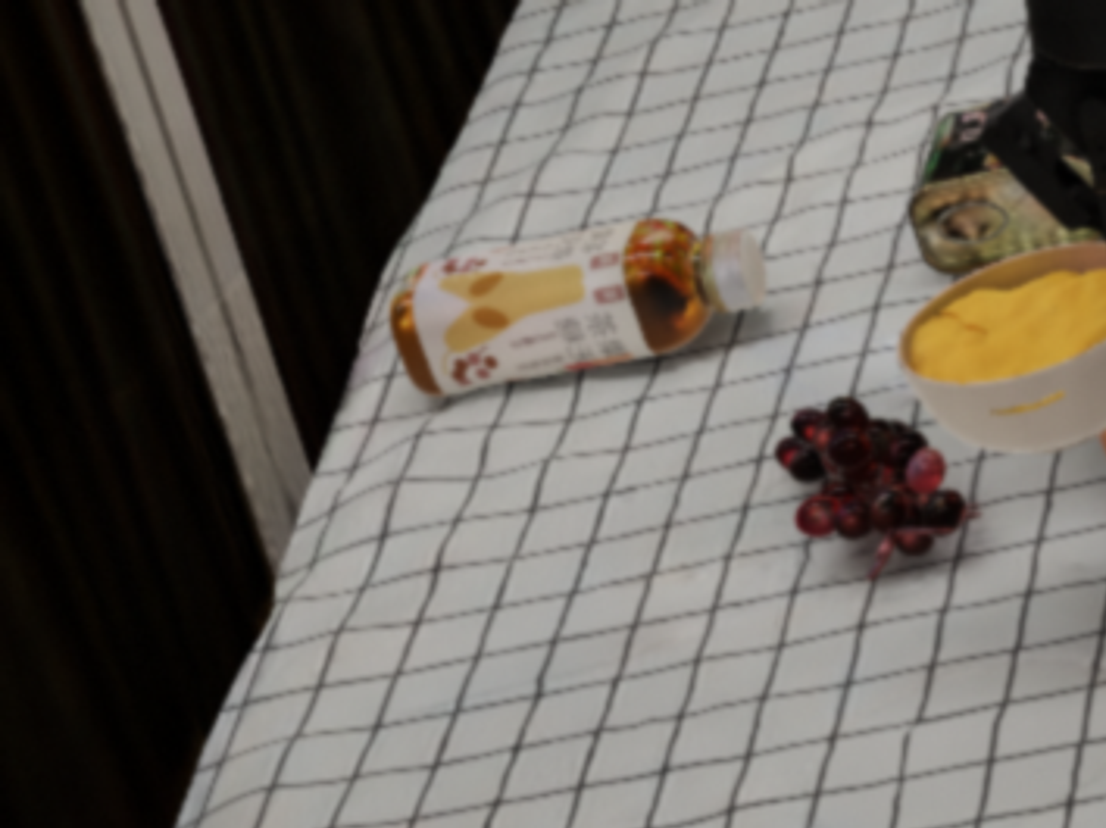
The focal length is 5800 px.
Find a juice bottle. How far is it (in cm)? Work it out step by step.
Pixel: (560, 314)
Endpoints: (393, 338), (711, 274)
Size in the image = √((711 − 393)² + (338 − 274)²) = 324 px
Real size ≈ 16.3 cm
Depth = focal length × real size ÷ size in the image = 5800 × 16.3 ÷ 324 = 291.8 cm
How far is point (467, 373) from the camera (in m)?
2.855
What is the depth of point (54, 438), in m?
3.299
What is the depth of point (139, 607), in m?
3.362
